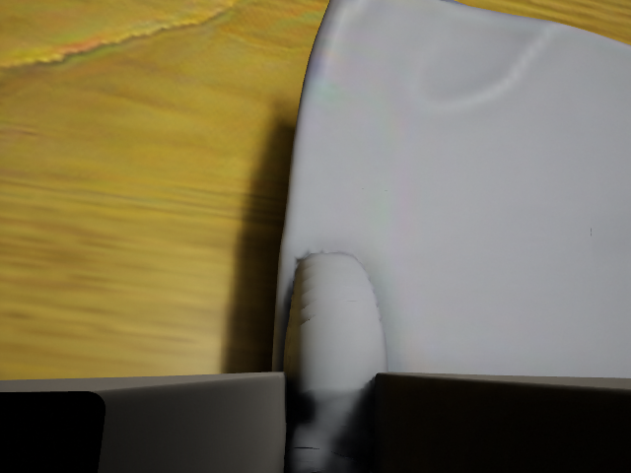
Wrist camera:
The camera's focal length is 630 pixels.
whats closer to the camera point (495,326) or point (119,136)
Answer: point (495,326)
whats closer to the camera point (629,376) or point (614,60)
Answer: point (629,376)
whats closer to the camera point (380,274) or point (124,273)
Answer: point (380,274)
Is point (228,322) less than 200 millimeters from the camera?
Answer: yes
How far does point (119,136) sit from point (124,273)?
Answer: 27 millimeters
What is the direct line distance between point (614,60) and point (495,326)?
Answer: 57 millimeters
